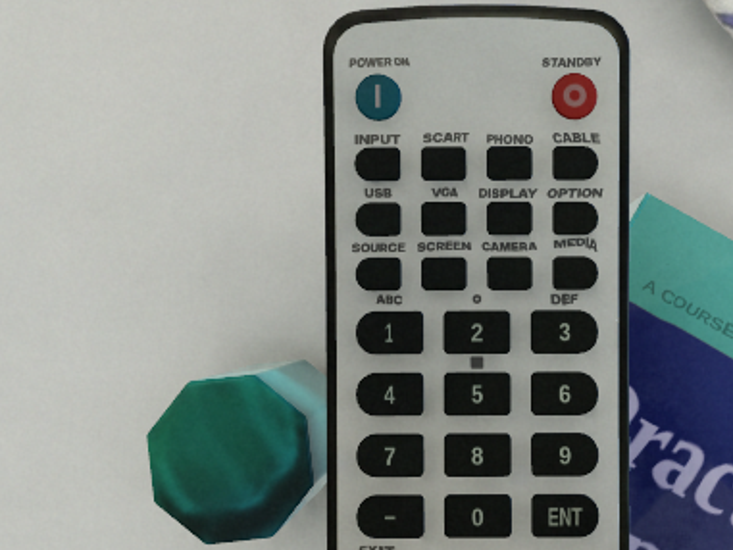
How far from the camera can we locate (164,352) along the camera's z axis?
29.2cm

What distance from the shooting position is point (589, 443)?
0.155m

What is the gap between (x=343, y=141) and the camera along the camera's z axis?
163mm

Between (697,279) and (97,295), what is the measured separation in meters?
0.166

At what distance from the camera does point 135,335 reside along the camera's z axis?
293mm

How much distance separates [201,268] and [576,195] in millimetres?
156

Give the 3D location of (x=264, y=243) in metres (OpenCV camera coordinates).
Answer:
(-0.028, -0.009, 0.289)

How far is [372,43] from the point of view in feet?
0.534

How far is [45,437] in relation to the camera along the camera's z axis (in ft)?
0.972

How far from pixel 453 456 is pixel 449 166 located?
46 mm

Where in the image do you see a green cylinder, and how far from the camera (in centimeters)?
(226, 468), 23.3 centimeters

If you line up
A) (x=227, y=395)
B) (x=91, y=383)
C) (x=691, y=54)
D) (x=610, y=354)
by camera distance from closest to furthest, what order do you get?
(x=610, y=354) < (x=227, y=395) < (x=691, y=54) < (x=91, y=383)

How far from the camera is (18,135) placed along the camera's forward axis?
0.978ft

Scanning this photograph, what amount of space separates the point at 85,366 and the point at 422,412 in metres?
0.161

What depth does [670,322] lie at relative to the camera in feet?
0.757

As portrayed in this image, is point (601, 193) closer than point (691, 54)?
Yes

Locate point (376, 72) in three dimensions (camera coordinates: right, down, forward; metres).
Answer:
(0.002, -0.032, 0.163)

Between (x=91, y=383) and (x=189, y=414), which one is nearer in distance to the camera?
(x=189, y=414)
